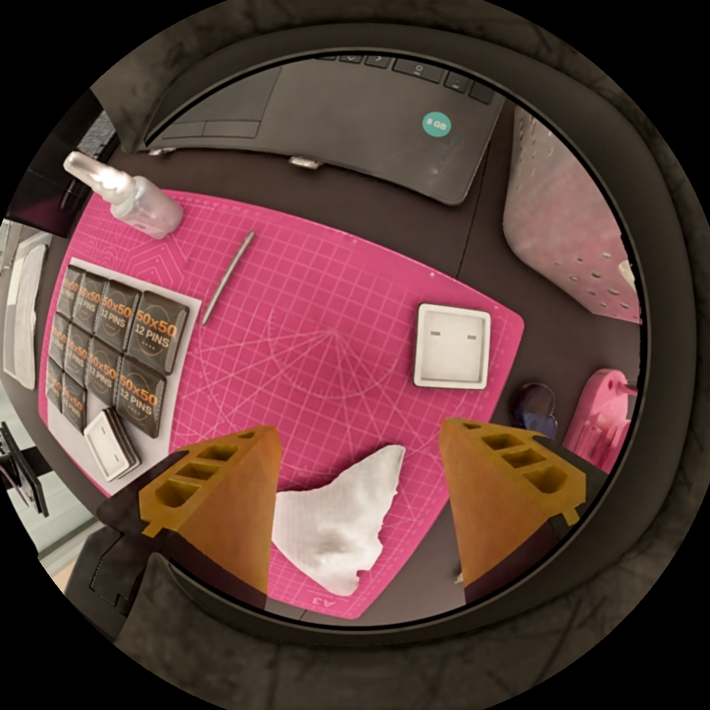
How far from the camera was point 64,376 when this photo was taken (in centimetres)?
14.0

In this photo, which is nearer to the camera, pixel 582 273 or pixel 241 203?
pixel 582 273

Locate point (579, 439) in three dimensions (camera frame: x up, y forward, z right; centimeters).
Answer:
(-6.7, 14.5, 17.9)

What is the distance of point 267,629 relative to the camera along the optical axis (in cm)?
0.9

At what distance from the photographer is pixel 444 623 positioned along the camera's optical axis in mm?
9

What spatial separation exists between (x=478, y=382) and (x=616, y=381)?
153 millimetres

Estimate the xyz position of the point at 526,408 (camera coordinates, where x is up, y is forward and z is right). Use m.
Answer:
(-0.035, 0.143, 0.113)

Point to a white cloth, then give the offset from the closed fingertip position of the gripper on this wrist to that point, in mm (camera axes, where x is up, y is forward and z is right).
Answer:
(344, 546), offset (-93, 40, -9)

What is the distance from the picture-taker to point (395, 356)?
15.3 centimetres

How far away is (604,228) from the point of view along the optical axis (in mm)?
63

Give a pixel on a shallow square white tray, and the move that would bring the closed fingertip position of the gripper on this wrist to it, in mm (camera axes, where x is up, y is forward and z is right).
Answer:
[437,334], offset (43, 55, 48)

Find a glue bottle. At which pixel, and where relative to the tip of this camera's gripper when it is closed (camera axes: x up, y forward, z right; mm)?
(161,211), offset (129, 29, -135)

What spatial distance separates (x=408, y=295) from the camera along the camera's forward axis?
0.503ft

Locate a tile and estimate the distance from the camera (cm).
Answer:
(76, 411), 14.0 cm

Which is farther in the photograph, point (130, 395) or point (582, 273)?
point (130, 395)

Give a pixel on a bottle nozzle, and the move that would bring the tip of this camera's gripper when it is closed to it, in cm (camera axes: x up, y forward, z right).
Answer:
[121,184], offset (13.1, -1.1, -14.0)

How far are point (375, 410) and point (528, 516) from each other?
4.64 inches

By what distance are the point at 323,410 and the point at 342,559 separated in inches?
4.22

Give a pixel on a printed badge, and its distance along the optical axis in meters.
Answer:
(91, 301), 0.140 meters

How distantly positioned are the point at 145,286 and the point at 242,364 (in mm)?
107

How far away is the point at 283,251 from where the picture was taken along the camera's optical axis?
0.497 feet

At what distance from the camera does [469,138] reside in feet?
0.386
